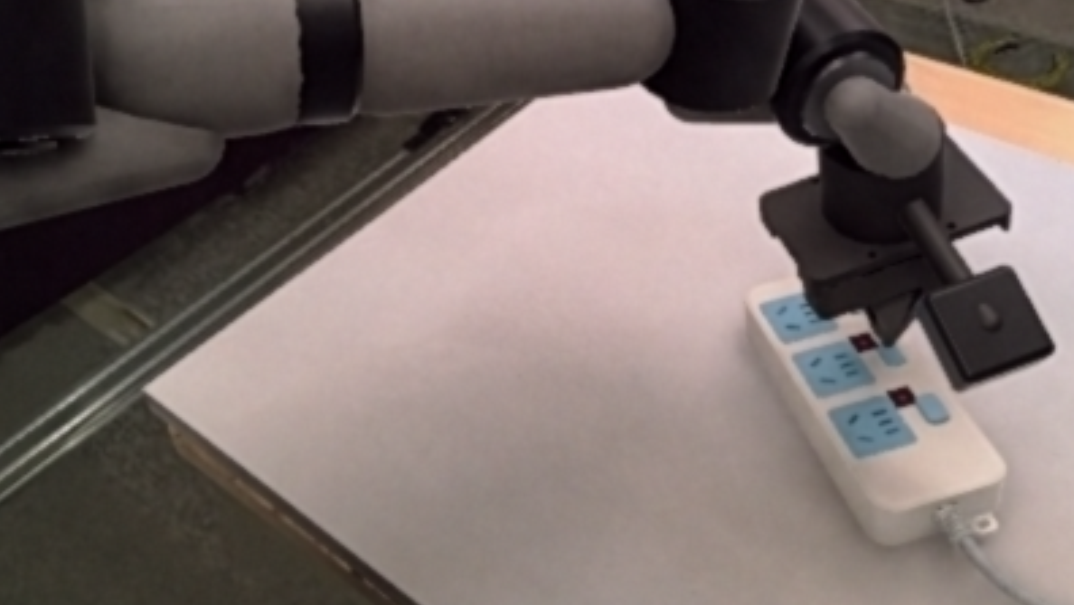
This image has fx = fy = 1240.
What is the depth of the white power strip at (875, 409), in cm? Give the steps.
Real size ≈ 7.5 cm
Edge pixels: (814, 448), (936, 371)
Apparent size = √((936 - 814)² + (448 - 371)²) = 144 px
Depth = focal length · real size / apparent size = 1240 · 7.5 / 144 = 64.6 cm
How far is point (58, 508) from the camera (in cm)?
148.9
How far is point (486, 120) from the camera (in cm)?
201.8
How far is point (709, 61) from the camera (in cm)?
47.5
